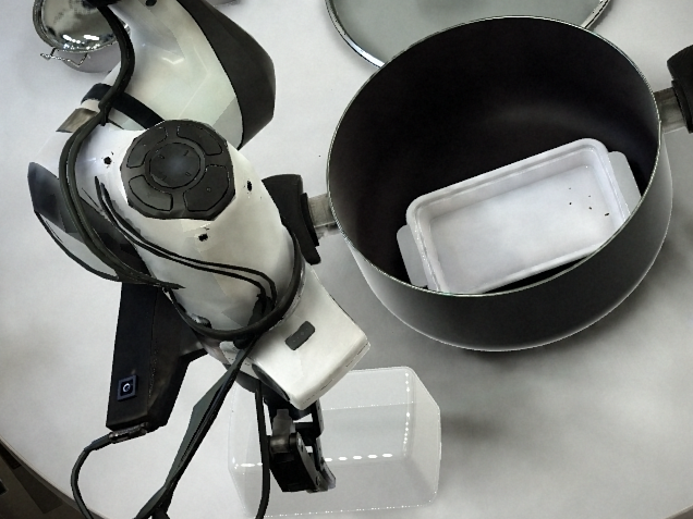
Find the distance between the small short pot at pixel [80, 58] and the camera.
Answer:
2.26 m, roughly.
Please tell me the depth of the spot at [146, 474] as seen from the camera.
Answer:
It's about 2.06 m away.
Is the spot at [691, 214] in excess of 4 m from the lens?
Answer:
no
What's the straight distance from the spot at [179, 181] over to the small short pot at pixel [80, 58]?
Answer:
Looks like 0.58 m.
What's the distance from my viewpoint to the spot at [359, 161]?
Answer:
It's roughly 2.09 m from the lens.
